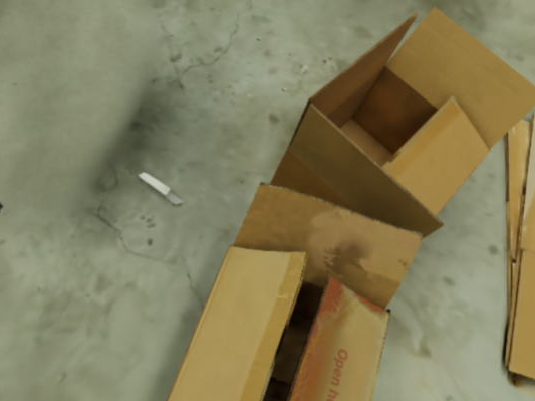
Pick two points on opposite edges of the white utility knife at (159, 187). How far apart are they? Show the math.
Real size ≈ 11.3 cm
Edges: (140, 173), (181, 202)
Size in pixels = sqrt((181 - 140)^2 + (202 - 173)^2) = 50 px
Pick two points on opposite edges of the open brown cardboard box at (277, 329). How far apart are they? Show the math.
Real size ≈ 30.4 cm
Edges: (204, 304), (379, 365)
Size in pixels = sqrt((379 - 204)^2 + (365 - 304)^2) = 185 px
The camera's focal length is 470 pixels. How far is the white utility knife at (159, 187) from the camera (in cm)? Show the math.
Distance from the camera = focal length * real size / size in pixels = 470 * 11.3 / 50 = 106.2 cm
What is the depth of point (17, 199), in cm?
100.2
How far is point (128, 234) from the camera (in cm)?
101.6
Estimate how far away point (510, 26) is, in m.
1.518
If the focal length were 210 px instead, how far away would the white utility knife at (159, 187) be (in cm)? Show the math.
Distance from the camera = focal length * real size / size in pixels = 210 * 11.3 / 50 = 47.5 cm
